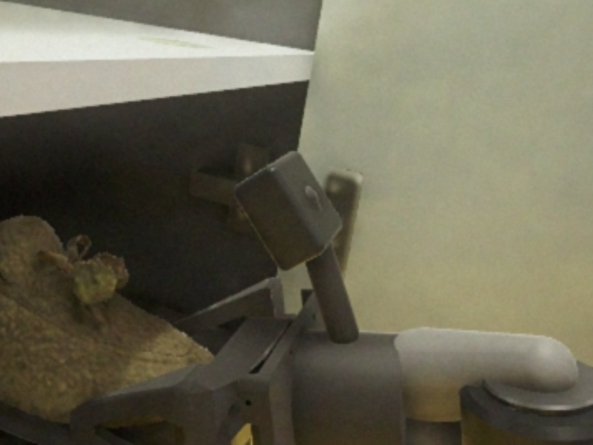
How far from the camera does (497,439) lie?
24.3 centimetres

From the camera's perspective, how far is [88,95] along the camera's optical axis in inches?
8.20

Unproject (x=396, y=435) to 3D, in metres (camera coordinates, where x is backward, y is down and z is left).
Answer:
(-0.282, 0.084, -0.039)

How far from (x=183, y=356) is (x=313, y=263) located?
8.5 centimetres

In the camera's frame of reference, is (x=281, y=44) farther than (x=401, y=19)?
Yes

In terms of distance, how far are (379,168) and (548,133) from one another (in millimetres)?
90

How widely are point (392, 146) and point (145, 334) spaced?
0.553 ft

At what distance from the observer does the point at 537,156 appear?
359mm

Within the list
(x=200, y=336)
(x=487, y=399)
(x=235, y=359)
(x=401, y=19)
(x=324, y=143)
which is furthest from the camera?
(x=200, y=336)

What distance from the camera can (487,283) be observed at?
1.260 ft

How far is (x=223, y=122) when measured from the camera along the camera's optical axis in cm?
44.4

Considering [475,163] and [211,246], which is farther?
[211,246]

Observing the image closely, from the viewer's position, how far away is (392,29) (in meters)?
0.367

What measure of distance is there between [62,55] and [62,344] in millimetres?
154

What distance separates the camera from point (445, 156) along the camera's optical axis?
0.375 m

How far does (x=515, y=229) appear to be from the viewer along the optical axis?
372 mm

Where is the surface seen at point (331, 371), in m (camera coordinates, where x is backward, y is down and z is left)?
(-0.292, 0.062, -0.014)

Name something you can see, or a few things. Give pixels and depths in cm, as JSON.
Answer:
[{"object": "brown fuzzy shoe", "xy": [15, 303], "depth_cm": 31.4}]
